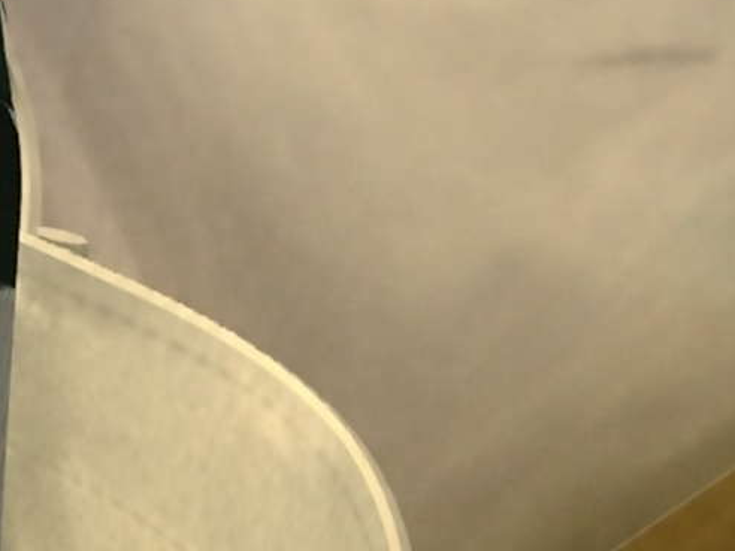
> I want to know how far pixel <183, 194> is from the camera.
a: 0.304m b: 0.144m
a
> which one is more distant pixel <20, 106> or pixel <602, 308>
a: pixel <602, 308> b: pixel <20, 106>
a
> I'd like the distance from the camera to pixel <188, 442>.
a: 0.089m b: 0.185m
b
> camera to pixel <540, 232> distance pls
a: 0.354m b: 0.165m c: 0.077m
a
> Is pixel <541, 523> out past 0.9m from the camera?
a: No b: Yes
a
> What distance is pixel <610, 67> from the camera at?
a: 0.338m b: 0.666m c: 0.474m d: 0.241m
a
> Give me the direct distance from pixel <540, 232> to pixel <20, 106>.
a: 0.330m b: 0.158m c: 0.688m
b
